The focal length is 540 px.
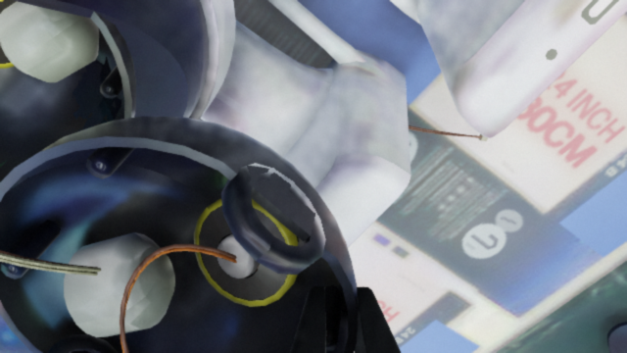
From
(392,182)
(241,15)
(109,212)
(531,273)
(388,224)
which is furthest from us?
(531,273)

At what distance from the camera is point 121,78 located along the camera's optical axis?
0.161m

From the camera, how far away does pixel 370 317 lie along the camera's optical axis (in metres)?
0.112

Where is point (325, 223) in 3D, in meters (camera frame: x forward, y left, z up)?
(0.117, -0.003, -0.010)

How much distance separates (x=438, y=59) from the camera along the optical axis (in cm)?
20.0

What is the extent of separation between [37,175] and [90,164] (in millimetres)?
24

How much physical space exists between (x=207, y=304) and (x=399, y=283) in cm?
25.0

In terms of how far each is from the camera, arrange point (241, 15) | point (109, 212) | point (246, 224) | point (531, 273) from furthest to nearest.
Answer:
point (531, 273) > point (241, 15) > point (109, 212) > point (246, 224)

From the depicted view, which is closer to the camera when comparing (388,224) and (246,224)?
(246,224)

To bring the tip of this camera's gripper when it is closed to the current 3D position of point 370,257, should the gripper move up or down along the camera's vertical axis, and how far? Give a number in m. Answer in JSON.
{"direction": "down", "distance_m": 0.028}

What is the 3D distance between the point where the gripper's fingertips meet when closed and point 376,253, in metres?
0.257

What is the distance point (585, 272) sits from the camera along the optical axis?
0.394 metres

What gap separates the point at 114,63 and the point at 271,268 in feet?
0.399

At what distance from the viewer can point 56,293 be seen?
0.491 ft

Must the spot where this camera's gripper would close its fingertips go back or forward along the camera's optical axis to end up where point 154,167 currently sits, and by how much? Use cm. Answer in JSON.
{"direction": "forward", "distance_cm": 2.3}

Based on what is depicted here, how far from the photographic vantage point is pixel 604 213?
365 mm

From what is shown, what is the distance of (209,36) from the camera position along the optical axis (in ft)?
0.689

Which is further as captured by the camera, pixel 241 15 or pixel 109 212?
pixel 241 15

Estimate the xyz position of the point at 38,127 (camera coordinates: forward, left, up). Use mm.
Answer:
(203, 103, 18)

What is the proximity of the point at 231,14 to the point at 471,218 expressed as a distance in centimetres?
21.7

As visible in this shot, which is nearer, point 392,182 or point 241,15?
point 392,182

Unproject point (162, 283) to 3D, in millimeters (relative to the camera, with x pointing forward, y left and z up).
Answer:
(143, 40, -28)

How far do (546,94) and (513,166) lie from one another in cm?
5.0

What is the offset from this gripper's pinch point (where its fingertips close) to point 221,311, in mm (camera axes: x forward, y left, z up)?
(40, 35, -12)

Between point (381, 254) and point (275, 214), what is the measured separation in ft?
0.928

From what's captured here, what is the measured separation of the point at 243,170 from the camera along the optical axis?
0.350ft

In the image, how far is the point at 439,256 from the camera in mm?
383
